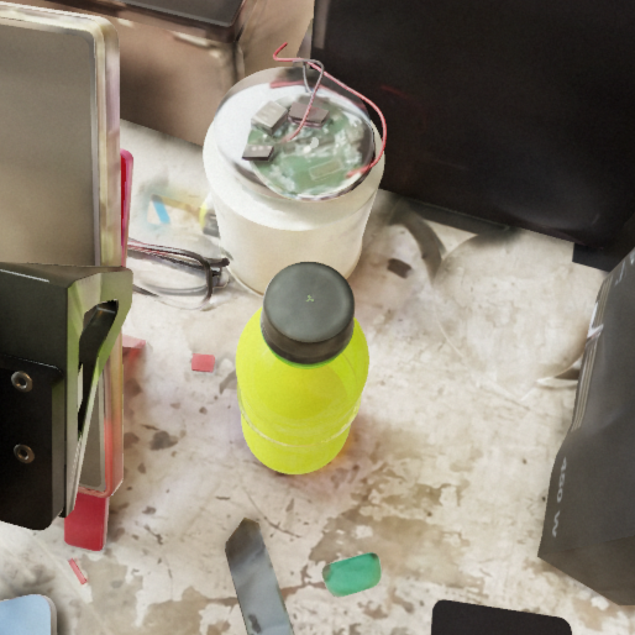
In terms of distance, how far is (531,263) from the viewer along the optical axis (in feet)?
1.44

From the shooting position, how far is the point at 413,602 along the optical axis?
0.35 m

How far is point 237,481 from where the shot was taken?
14.70 inches

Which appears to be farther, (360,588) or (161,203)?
(161,203)

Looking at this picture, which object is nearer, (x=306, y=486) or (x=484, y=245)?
(x=306, y=486)

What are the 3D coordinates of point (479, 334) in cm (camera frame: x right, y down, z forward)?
(10.0, 1.0, 41.6)

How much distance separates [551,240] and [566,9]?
7.17 inches

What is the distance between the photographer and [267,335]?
0.24 metres

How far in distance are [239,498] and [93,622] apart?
89mm

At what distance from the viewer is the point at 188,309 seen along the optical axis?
40.9 cm

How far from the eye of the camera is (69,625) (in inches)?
13.48

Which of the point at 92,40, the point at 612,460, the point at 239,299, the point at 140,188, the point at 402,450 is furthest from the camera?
the point at 140,188

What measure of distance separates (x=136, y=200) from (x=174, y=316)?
0.284ft

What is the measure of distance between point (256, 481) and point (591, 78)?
268mm

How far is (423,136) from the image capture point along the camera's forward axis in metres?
0.39

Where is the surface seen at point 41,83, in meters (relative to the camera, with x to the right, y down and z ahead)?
(-0.083, -0.071, 0.204)

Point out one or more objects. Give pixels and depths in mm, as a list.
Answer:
- black spectacles [221,281]: 404 mm
- green circuit board [329,164]: 320 mm
- metal blade [247,539]: 359 mm

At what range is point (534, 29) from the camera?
1.000ft
